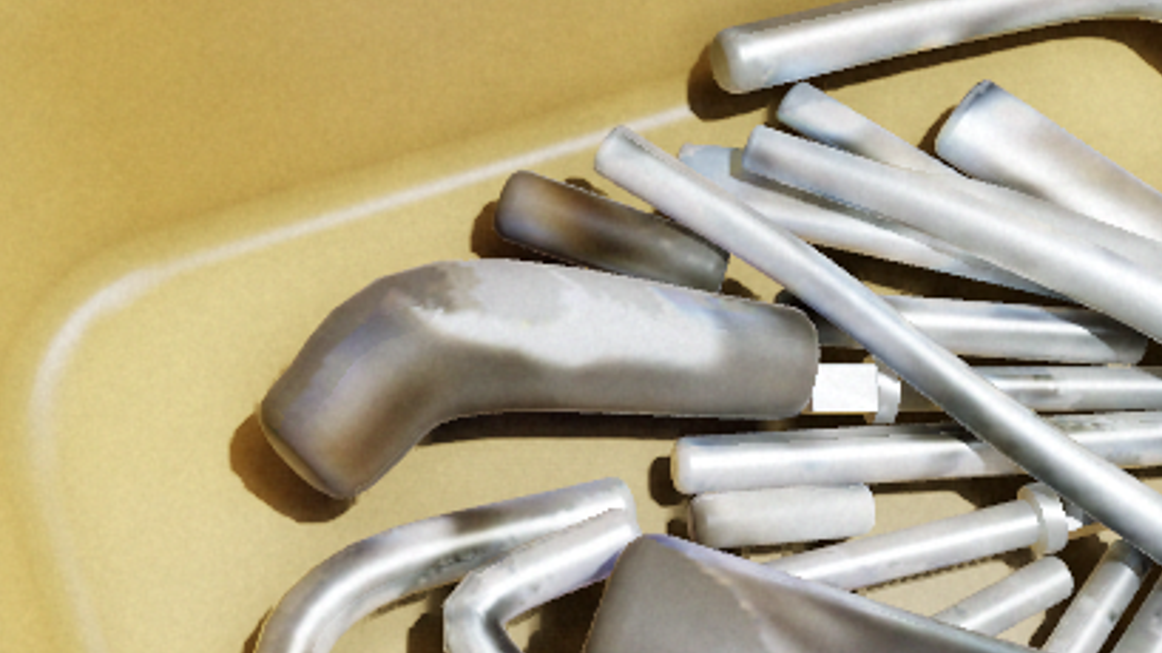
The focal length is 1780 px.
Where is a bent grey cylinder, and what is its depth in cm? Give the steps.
Position in the image: (745, 364)
Edges: (258, 403), (794, 306)
Apparent span = √((794 − 258)² + (403 − 306)²) = 545 px
Actual span ≈ 5.5 cm
Distance from the camera = focal length × actual span / apparent span = 1780 × 5.5 / 545 = 18.0 cm
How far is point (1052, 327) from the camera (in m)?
0.19
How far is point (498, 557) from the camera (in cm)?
17.0
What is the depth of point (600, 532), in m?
0.17
